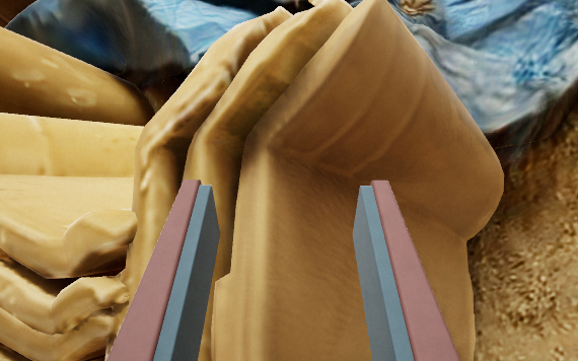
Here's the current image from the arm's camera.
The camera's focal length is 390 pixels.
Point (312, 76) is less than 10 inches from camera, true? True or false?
true
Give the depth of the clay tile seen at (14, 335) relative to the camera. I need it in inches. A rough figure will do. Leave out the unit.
6
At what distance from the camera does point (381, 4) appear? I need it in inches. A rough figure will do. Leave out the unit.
5
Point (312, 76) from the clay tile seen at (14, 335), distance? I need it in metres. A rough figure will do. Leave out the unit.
0.15
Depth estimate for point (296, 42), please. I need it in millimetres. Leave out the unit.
122
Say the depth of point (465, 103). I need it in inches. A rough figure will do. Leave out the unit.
14
